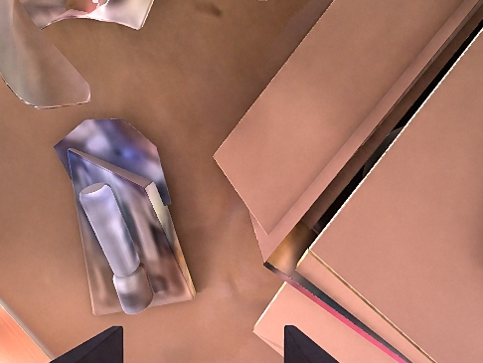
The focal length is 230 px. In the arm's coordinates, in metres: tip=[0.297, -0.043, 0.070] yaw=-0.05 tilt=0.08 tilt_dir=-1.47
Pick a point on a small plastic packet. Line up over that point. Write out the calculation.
Small plastic packet: at (122, 275)
Spot straight below the gripper: (218, 193)
Offset right in the image: about -0.077 m
Offset up in the image: about -0.059 m
Image right, in the arm's axes = (cos(yaw), sin(yaw)) = (cos(-0.05), sin(-0.05)) = (0.999, -0.050)
Image up, in the arm's axes = (-sin(yaw), cos(yaw)) = (0.050, 0.999)
Move = offset right * image right + offset up * image up = -0.077 * (0.999, -0.050) + (-0.059) * (0.050, 0.999) = (-0.080, -0.055) m
Target = tip + move = (0.297, -0.043) + (-0.080, -0.055) = (0.217, -0.098) m
Length of the move = sqrt((-0.080)^2 + (-0.055)^2) = 0.097 m
Lined up before moving (within 0.02 m)? 0.097 >= 0.02, so no
